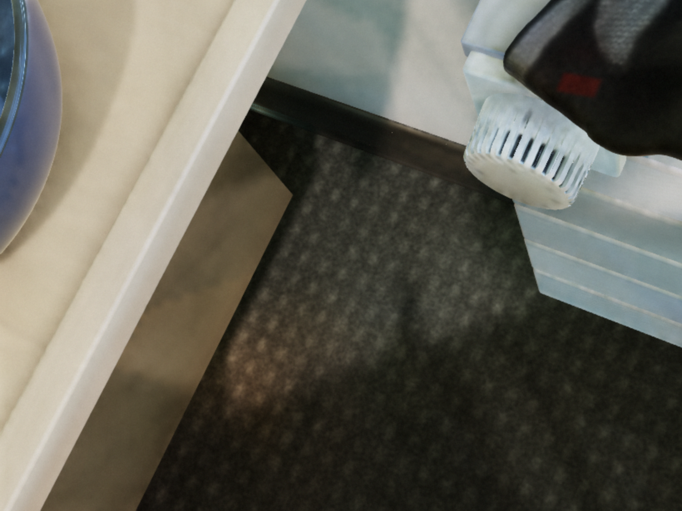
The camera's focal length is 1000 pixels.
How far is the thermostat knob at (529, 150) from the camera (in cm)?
48.8
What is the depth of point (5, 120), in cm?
32.8
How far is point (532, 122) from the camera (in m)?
0.475
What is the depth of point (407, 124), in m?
1.039
